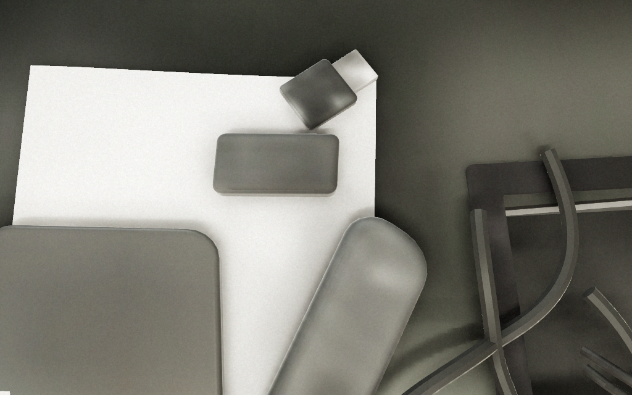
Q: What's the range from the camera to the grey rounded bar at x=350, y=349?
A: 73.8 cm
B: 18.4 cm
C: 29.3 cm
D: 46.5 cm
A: B
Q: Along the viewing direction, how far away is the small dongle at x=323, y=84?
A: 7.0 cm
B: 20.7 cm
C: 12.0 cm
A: B
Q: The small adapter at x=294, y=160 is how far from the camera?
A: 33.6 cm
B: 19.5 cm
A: B
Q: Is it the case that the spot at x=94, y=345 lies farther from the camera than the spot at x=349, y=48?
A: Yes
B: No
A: B
